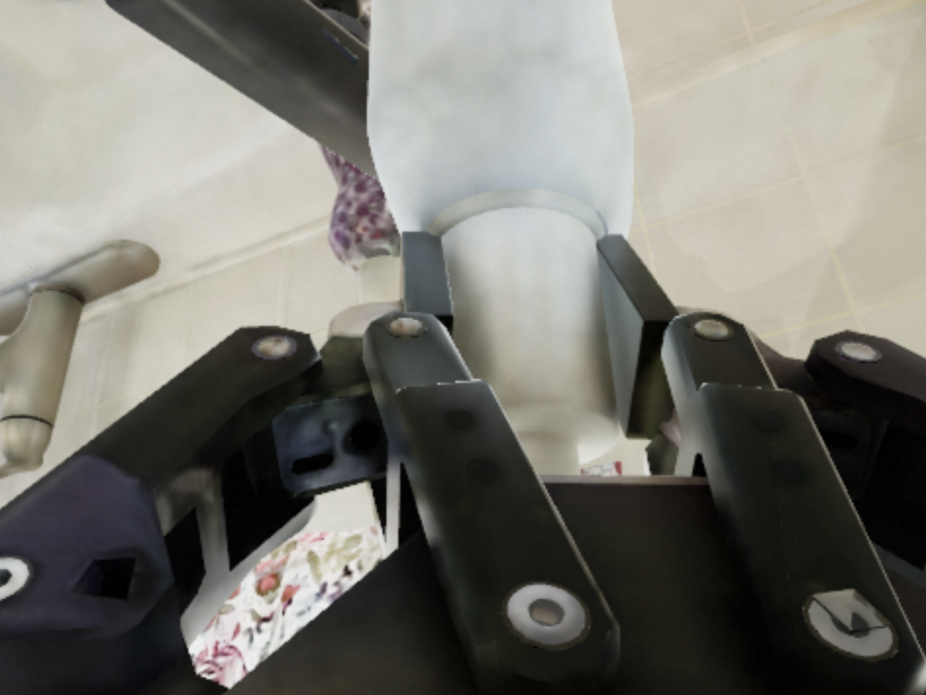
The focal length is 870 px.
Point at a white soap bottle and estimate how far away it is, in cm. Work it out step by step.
Location: (454, 91)
Edges: (370, 19), (613, 19)
Apparent size = 613 - 370 = 243 px
Physical size ≈ 4.4 cm
Depth = focal length × physical size / apparent size = 870 × 4.4 / 243 = 15.8 cm
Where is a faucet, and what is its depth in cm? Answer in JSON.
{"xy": [36, 395], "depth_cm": 81.9}
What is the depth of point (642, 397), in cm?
13.7
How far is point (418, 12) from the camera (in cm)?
15.3
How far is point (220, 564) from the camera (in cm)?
10.6
